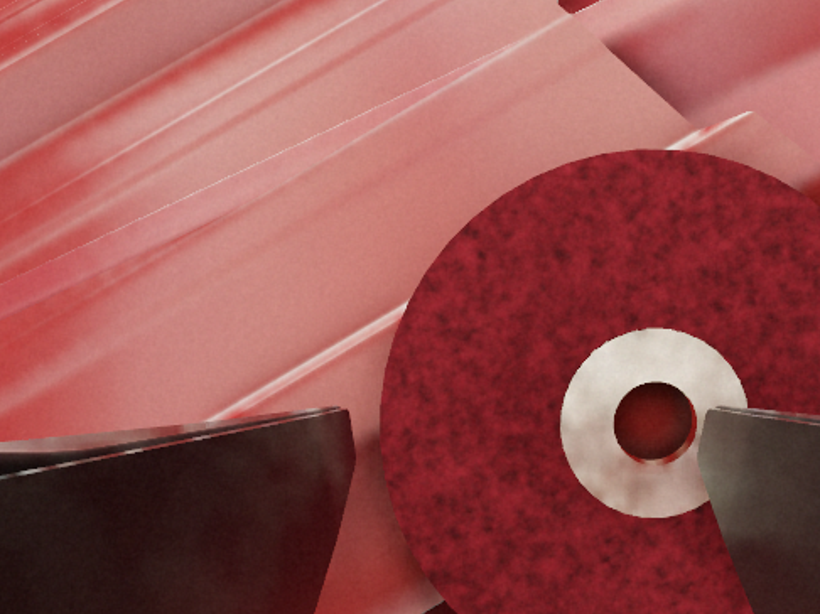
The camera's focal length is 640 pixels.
### What lateral offset do the fingertips have to make up to be aligned with the cutting disc at x=701, y=263 in cm?
right 3

### How far away along the pointing direction is the surface at x=493, y=323 from the gripper fingertips in cm?
2

### What's the approach-axis offset to the cutting disc at x=701, y=263 from the fingertips in cm?
3

